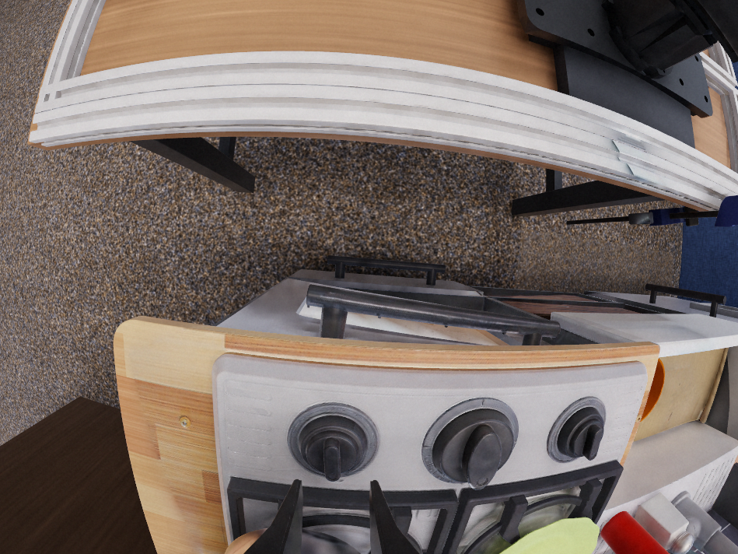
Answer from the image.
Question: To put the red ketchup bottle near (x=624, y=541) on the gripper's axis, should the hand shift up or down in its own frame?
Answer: down

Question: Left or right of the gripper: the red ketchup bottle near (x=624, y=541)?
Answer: right

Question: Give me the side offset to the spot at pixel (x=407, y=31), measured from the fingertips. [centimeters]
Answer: right: 4.0 cm

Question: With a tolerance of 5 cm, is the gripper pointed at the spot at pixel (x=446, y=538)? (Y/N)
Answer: N

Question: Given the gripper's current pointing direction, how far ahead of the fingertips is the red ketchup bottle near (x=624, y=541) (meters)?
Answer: about 0.028 m

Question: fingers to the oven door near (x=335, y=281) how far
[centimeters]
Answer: about 41.3 cm

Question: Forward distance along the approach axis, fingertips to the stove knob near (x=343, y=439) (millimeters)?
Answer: about 33 mm

